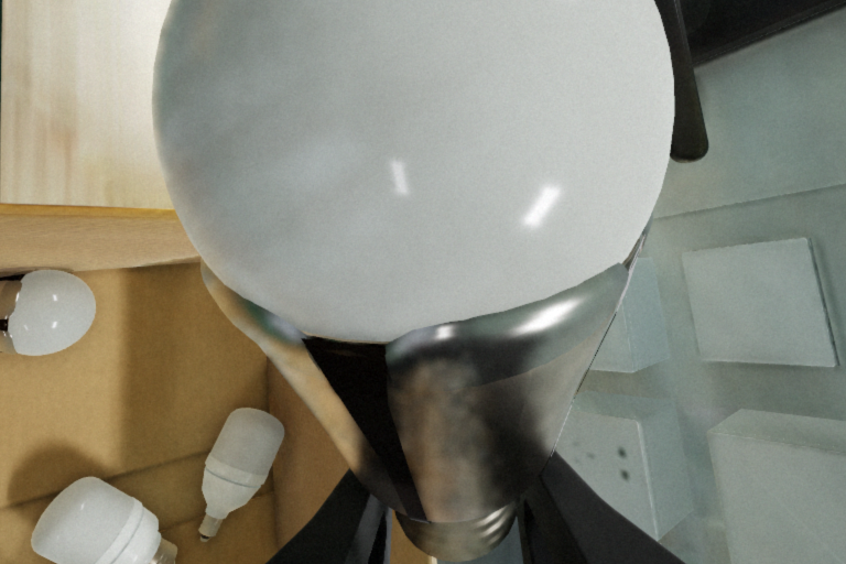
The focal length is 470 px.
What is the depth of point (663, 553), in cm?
5.6
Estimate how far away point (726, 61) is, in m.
0.37
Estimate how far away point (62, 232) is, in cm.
20.7
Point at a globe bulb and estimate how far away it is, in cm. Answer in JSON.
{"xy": [36, 296], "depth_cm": 30.8}
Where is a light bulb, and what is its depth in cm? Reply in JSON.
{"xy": [410, 237], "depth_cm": 3.5}
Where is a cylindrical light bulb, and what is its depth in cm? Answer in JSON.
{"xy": [246, 430], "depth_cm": 37.9}
